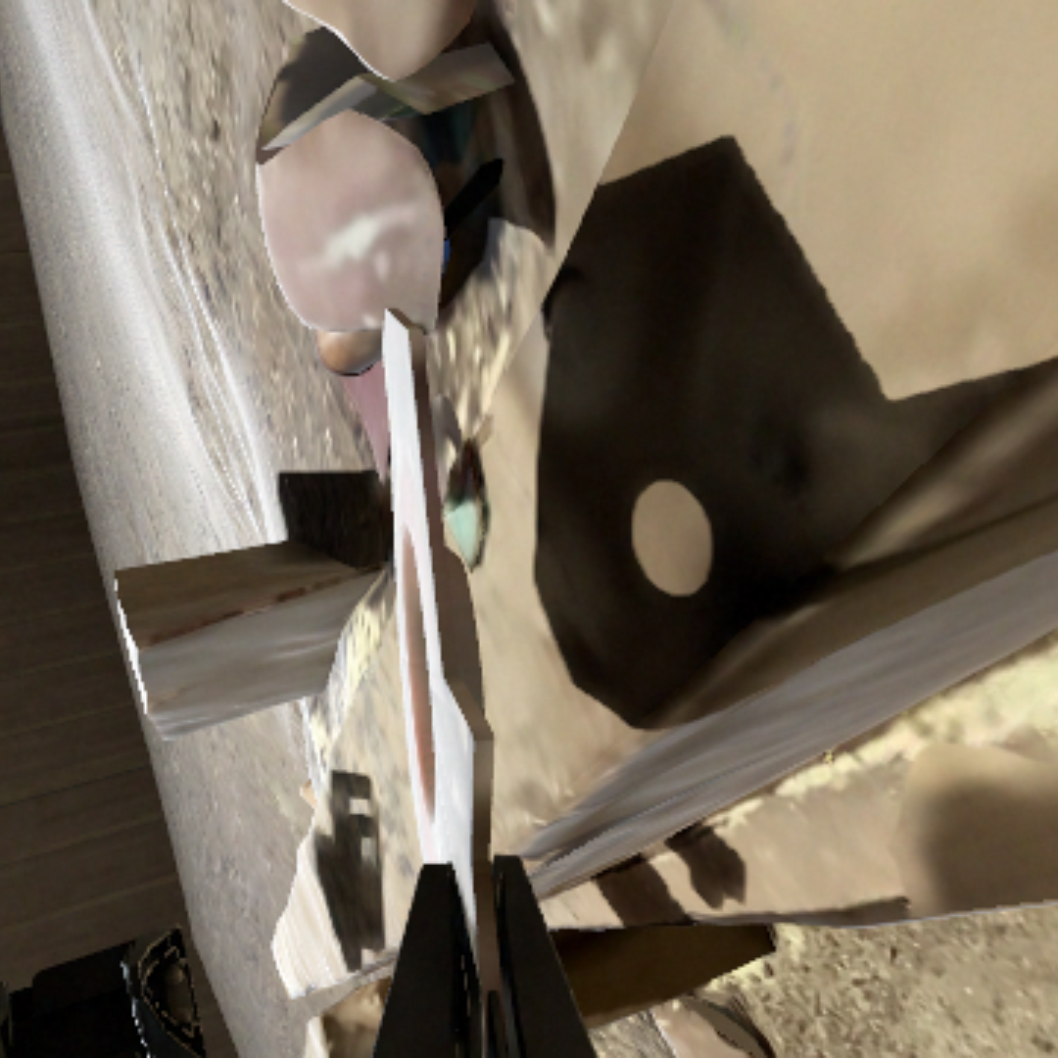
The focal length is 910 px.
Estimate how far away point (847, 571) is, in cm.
12.6
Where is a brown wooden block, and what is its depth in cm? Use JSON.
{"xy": [283, 615], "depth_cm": 40.8}
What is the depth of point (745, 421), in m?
0.13
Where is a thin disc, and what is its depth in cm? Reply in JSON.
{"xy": [454, 668], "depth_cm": 10.9}
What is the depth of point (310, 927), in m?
0.68
